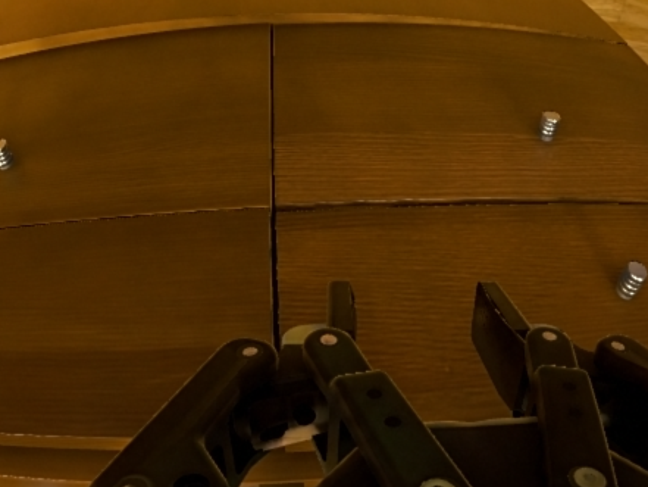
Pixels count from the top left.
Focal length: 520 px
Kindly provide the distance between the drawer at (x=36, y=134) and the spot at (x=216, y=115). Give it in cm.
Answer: 12.8 centimeters
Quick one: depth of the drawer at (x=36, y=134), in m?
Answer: 0.312 meters
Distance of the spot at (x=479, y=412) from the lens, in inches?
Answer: 7.7 inches
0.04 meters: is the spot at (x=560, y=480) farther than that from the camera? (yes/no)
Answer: Yes
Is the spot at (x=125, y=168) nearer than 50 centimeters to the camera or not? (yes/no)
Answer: Yes
